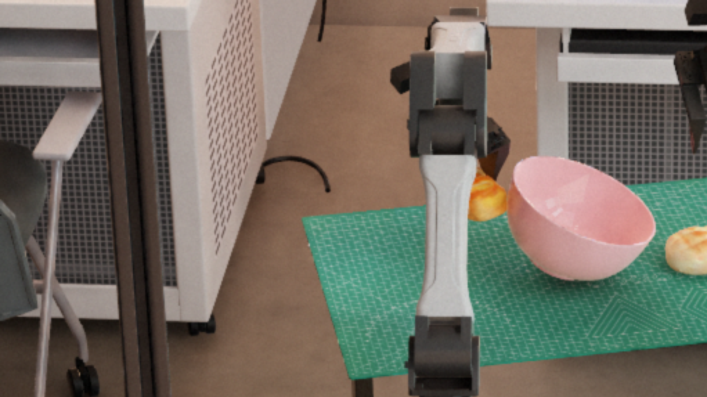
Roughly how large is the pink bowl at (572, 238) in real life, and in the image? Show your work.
Real span ≈ 18.6 cm
Opposite edges: (509, 190), (638, 255)
Apparent span = sqrt((638 - 509)^2 + (255 - 190)^2) = 144 px
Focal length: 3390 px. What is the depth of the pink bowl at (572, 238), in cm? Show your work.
Depth = focal length * real span / apparent span = 3390 * 18.6 / 144 = 437.9 cm
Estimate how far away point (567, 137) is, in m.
5.535
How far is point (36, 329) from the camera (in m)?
5.851
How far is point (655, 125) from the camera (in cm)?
551.2
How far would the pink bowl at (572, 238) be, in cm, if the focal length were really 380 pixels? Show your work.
Depth = focal length * real span / apparent span = 380 * 18.6 / 144 = 49.1 cm
